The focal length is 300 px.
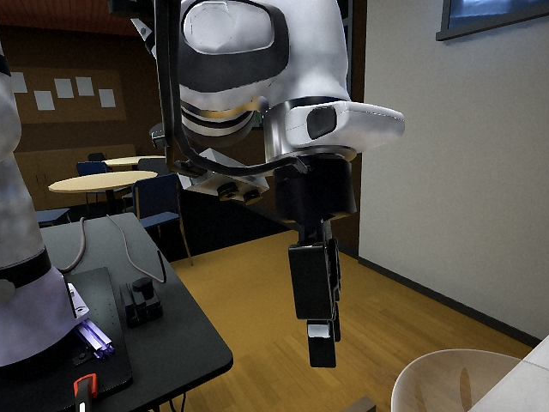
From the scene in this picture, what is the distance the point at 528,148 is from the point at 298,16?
168.8cm

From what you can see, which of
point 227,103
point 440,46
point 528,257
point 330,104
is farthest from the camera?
point 440,46

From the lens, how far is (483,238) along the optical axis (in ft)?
5.599

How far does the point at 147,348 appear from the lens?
1.724ft

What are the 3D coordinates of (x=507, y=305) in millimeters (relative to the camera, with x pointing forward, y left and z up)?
(1666, -1259, -540)

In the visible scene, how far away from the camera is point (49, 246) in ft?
3.318

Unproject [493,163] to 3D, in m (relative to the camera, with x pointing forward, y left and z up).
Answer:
(1.597, -1.137, 0.222)

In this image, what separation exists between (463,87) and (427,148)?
37.1 cm

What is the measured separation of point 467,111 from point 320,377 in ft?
5.178

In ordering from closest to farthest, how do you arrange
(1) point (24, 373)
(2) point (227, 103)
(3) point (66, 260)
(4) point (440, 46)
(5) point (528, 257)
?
(2) point (227, 103), (1) point (24, 373), (3) point (66, 260), (5) point (528, 257), (4) point (440, 46)

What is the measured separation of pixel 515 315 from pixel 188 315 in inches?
71.64

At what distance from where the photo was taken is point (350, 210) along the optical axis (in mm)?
272

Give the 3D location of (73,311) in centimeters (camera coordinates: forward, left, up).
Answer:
(50.7, 33.9, -17.7)

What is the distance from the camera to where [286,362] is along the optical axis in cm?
156.1

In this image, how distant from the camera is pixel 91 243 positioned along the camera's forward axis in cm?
102.4

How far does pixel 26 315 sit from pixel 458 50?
205.9 centimetres

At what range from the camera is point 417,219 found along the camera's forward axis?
6.677 ft

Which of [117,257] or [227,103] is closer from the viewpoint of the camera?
[227,103]

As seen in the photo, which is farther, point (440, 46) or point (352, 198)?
point (440, 46)

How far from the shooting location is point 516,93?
1.462 m

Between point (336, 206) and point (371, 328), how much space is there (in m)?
1.764

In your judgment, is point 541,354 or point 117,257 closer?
point 541,354

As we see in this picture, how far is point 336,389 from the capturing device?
1.398 meters
